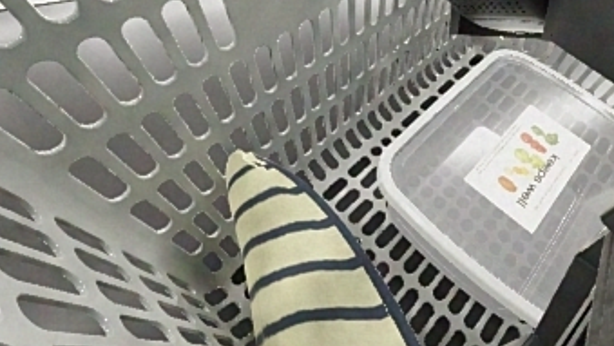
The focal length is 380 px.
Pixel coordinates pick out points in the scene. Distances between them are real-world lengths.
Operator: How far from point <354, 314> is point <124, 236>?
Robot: Straight line: 0.119 meters.
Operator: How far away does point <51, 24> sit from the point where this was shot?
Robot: It's about 0.138 meters away.
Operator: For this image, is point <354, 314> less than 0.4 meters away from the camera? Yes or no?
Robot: Yes
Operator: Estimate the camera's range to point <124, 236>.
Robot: It's 0.210 meters away.
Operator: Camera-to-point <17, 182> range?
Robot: Its depth is about 0.155 meters.
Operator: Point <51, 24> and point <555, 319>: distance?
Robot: roughly 0.218 meters
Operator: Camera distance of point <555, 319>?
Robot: Maybe 0.150 meters.
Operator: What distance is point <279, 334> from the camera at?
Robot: Roughly 0.166 meters.
